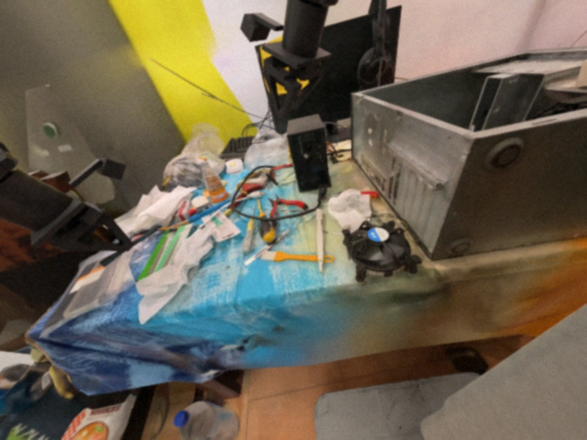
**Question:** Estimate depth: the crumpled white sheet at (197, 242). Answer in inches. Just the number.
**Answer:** 16.3

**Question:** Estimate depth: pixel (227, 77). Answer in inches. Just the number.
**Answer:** 34.2

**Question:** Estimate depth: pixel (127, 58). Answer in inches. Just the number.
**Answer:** 32.1

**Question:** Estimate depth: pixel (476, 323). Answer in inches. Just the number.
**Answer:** 16.0

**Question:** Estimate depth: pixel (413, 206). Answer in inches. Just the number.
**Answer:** 12.8

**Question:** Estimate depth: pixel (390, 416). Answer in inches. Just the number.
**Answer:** 20.3

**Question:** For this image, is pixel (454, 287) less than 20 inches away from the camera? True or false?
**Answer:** True

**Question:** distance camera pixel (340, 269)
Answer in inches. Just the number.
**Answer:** 12.8

